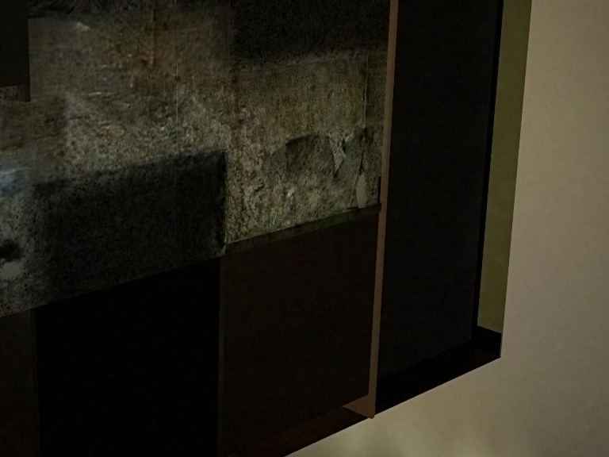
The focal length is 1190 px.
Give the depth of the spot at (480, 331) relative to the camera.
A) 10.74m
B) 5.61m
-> B) 5.61m
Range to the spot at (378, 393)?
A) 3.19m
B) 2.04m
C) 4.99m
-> C) 4.99m
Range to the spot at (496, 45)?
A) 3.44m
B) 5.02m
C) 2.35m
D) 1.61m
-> B) 5.02m
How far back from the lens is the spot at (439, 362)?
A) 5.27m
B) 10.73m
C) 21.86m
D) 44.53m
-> A) 5.27m
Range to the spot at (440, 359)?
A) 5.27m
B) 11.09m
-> A) 5.27m
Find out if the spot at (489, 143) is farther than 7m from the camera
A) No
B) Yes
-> A) No
